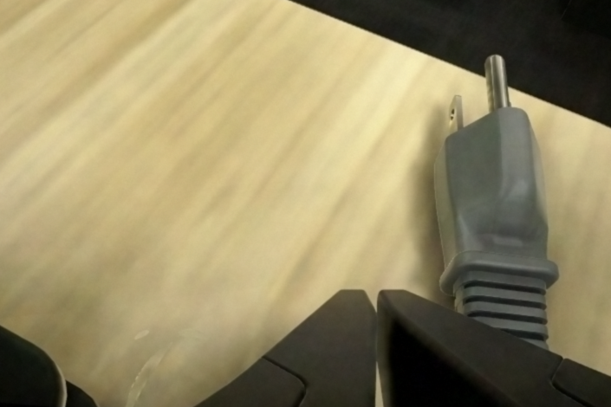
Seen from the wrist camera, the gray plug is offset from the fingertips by 32 mm right.
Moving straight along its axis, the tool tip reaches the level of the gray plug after 29 mm.
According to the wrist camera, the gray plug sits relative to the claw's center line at 5 mm up.
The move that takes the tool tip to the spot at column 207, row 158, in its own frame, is 35 mm left, 17 mm up and 60 mm forward.
